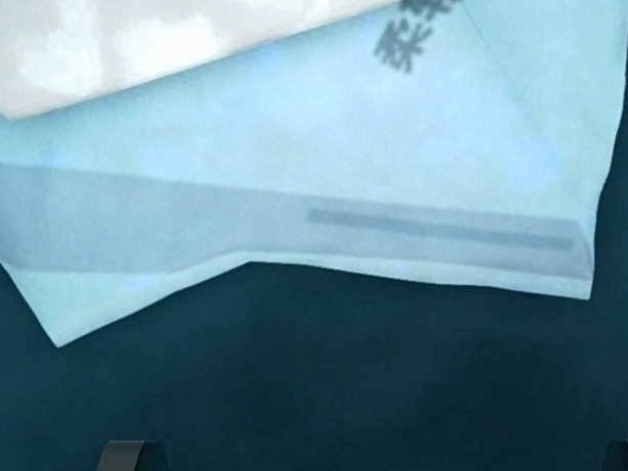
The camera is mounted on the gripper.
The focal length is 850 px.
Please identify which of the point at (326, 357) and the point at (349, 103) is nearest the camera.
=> the point at (349, 103)
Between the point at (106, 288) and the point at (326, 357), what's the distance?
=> 50 mm
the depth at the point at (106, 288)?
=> 136 mm
